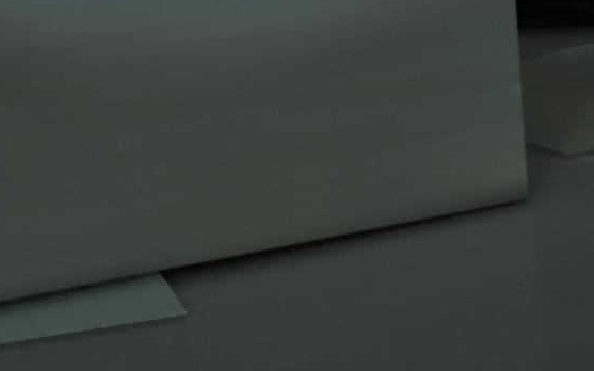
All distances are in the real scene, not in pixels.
The distance of the spot at 461,247 from the spot at 325,130 is about 3.7 cm.
Between the spot at 71,42 and the spot at 524,168, the lens is nearest to the spot at 71,42.
From the lens, the spot at 325,130 is about 25.2 cm away.
The depth of the spot at 461,247 is 24.6 cm.
Compared with the spot at 176,355, the spot at 322,212 is farther from the lens by 4.6 cm.
The range from the camera to the spot at 397,302 is 22.1 cm.
The direct distance between the spot at 397,302 and the spot at 524,168 works out to 6.3 cm.
